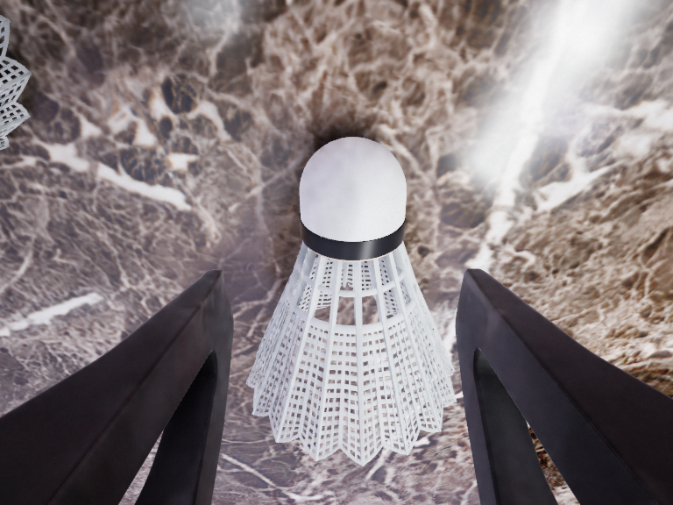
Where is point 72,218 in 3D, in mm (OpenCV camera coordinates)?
(-77, -10, 168)

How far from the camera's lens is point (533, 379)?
69 millimetres

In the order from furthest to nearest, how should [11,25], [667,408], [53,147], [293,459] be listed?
[293,459] > [53,147] > [11,25] > [667,408]

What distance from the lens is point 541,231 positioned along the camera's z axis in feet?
0.560

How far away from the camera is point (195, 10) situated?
0.124 m

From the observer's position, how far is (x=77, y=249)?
177mm

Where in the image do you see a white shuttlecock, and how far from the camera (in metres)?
[352, 199], 0.130 metres

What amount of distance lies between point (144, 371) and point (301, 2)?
0.291 feet

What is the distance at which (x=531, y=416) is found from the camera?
70 mm

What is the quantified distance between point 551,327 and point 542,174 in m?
0.089

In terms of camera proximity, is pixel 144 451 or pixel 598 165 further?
pixel 598 165

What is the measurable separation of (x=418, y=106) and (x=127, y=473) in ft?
0.353

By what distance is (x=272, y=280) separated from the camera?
7.37 inches

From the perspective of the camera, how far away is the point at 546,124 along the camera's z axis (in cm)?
14.4

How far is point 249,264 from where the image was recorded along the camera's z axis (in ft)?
0.596

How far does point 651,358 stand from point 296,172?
0.513 feet

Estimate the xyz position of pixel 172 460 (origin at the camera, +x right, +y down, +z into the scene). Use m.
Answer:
(-0.025, 0.032, 0.089)

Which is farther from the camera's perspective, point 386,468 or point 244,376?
point 386,468
